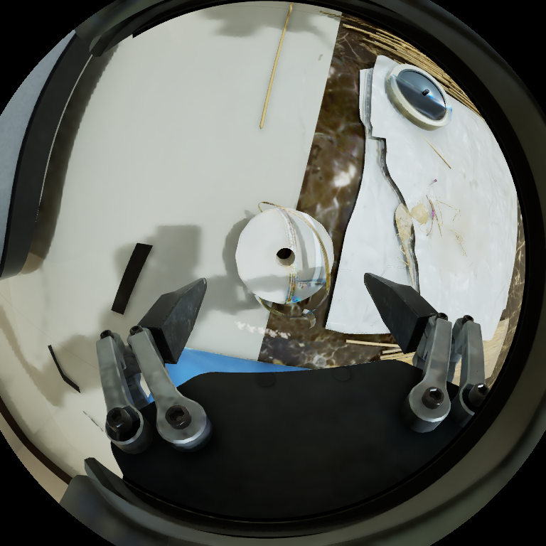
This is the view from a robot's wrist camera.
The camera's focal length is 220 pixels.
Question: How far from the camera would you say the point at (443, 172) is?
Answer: 18 centimeters

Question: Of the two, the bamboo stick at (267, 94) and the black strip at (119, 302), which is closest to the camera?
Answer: The bamboo stick

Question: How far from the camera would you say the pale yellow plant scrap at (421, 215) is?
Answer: 19 centimeters

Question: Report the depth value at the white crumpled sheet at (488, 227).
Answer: 19 centimeters

